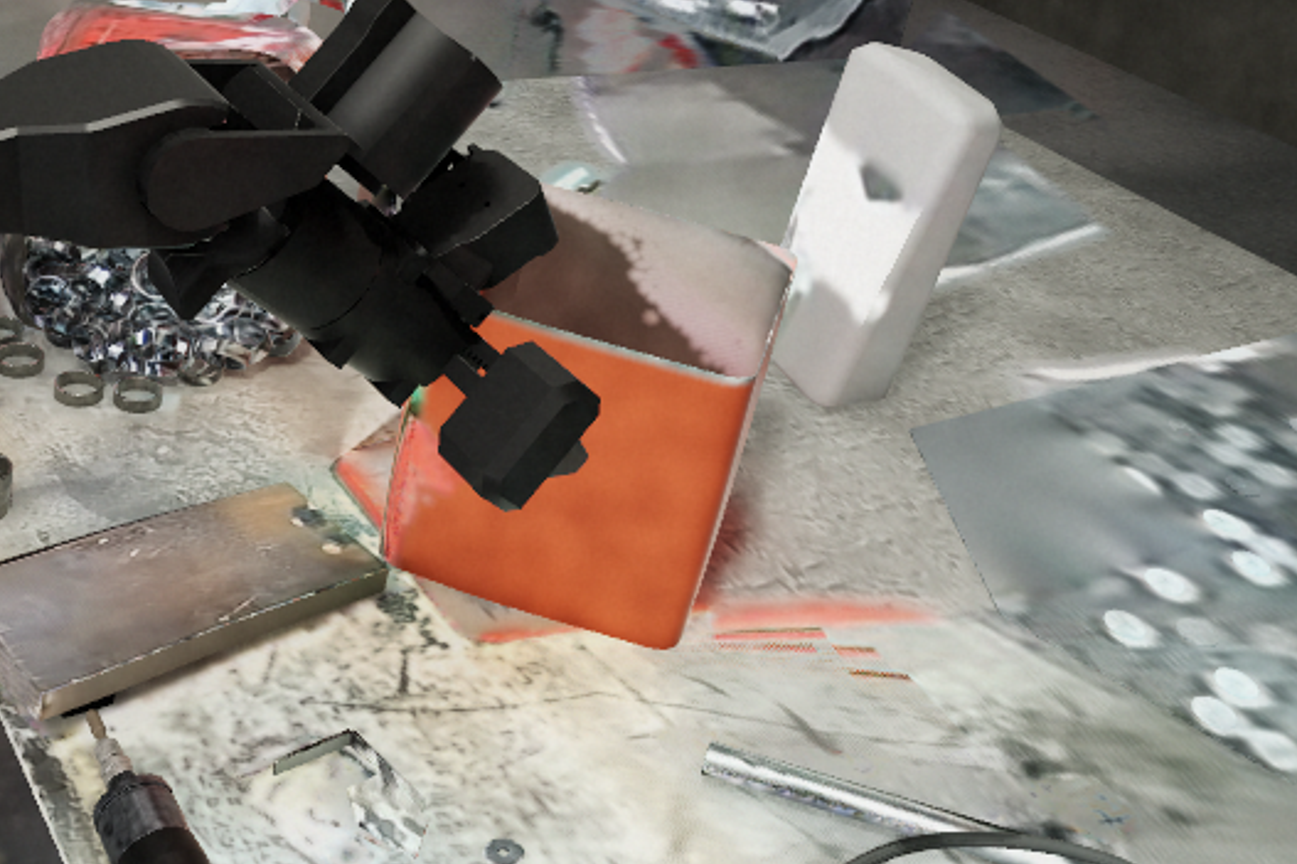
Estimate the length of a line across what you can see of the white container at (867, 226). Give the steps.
Real size ≈ 33.2 cm
Opposite edges: (797, 386), (939, 64)
Apparent size = √((939 - 797)² + (386 - 64)²) = 352 px
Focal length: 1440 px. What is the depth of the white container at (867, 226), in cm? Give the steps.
Distance from the camera = focal length × real size / apparent size = 1440 × 33.2 / 352 = 135.8 cm
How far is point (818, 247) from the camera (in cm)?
138.0
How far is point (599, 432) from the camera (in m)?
0.955
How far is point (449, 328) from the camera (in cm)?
61.4
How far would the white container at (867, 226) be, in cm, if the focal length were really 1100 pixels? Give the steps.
Distance from the camera = focal length × real size / apparent size = 1100 × 33.2 / 352 = 103.8 cm
